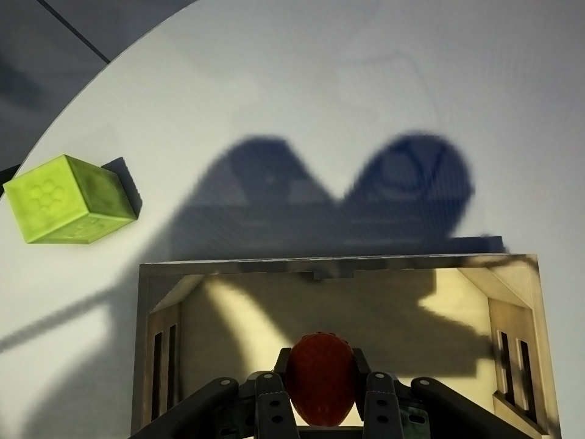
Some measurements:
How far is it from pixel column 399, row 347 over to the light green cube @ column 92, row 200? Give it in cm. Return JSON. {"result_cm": 29.2}
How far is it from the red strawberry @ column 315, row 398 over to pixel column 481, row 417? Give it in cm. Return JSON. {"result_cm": 7.1}
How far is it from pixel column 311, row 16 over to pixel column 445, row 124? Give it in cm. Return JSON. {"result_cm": 18.5}
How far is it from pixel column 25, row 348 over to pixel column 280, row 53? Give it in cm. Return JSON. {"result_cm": 38.2}
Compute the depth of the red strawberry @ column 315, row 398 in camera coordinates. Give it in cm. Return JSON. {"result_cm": 12.3}
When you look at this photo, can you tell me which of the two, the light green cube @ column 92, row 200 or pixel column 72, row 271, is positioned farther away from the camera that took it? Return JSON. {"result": "pixel column 72, row 271"}
